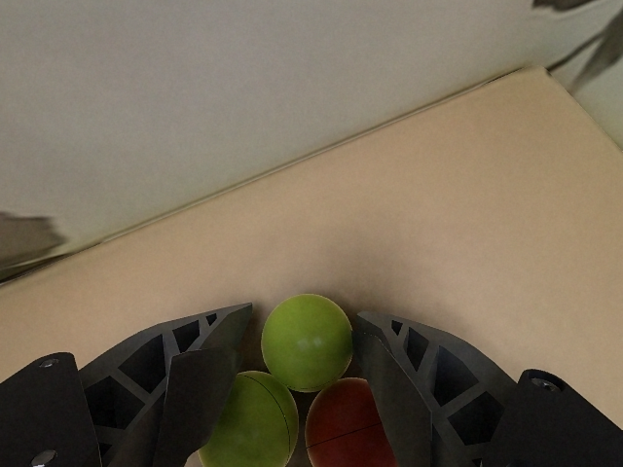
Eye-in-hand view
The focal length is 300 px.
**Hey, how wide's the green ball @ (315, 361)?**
3.2 cm

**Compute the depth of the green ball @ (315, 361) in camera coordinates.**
9.5 cm or so.

